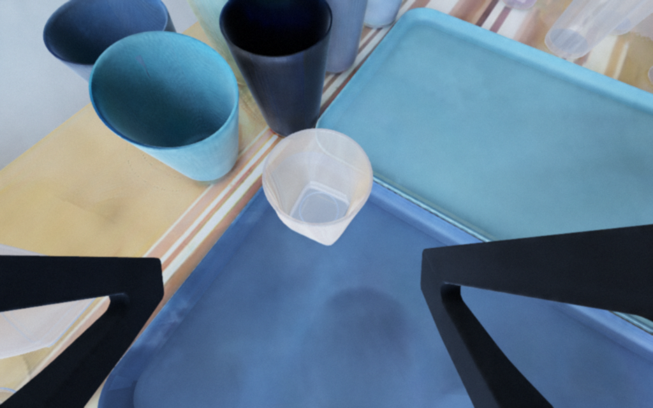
[request] Between pixel <381, 398> and the teal tumbler at <170, 127>, which is nearer the lens? Tell me briefly.
[reply] Pixel <381, 398>, it seems.
[request] If you measured from the camera, how much farther would pixel <384, 102> be than pixel <246, 317>? Answer in centimetres. Tell me briefly.
[reply] It's 8.2 cm farther away.
[request] quick q: the clear square-based cup at <308, 176> under 36 cm from the cam? Write 1 for yes and 0 for no.
[reply] 1
